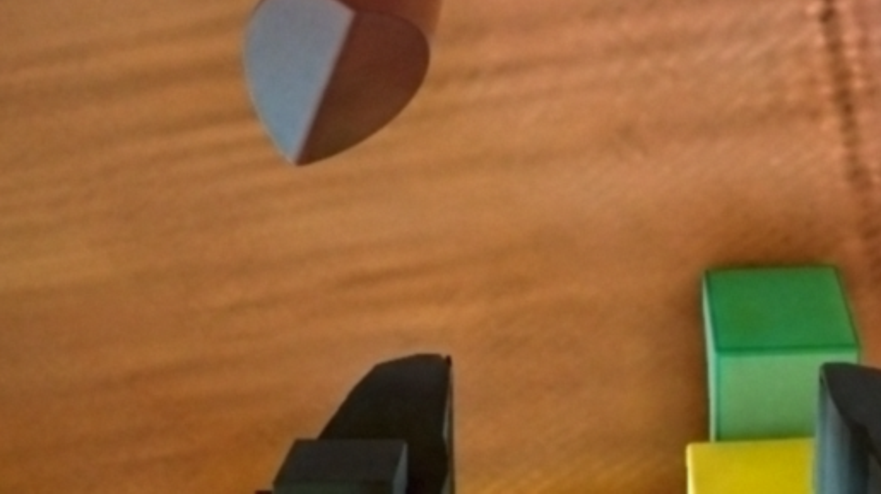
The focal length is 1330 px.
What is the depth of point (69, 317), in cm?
30.2
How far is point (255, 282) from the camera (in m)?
0.297
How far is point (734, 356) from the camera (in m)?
0.267
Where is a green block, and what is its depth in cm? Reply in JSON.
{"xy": [791, 318], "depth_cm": 27.5}
